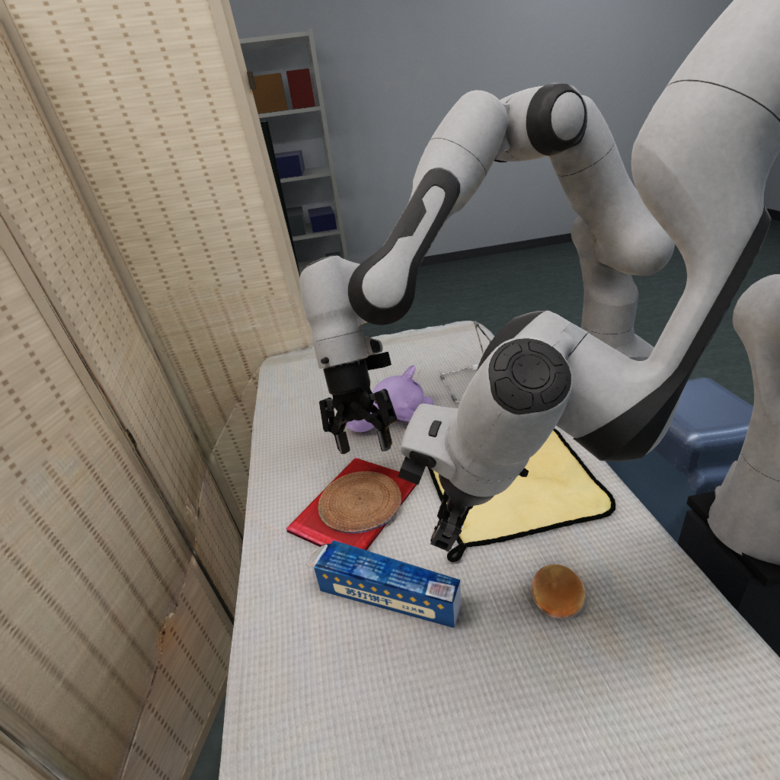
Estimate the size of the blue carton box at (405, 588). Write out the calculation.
Real size ≈ 24.0 cm
Opposite edges: (307, 559), (460, 605)
Apparent size = √((460 − 307)² + (605 − 559)²) = 160 px
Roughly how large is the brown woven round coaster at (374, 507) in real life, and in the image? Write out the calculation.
Real size ≈ 15.6 cm
Opposite edges: (318, 502), (400, 502)
Apparent size = 400 − 318 = 82 px
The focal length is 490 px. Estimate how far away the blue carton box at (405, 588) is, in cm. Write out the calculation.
Distance = focal length × real size / apparent size = 490 × 24.0 / 160 = 73.5 cm
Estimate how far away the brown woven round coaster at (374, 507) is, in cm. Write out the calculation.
Distance = focal length × real size / apparent size = 490 × 15.6 / 82 = 93.2 cm
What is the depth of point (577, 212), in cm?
96.8
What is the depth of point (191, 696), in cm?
120.4
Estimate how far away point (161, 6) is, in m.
1.109
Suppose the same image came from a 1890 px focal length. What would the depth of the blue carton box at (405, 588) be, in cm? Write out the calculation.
Distance = focal length × real size / apparent size = 1890 × 24.0 / 160 = 283.5 cm
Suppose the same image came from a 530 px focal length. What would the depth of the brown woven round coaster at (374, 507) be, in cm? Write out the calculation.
Distance = focal length × real size / apparent size = 530 × 15.6 / 82 = 100.8 cm
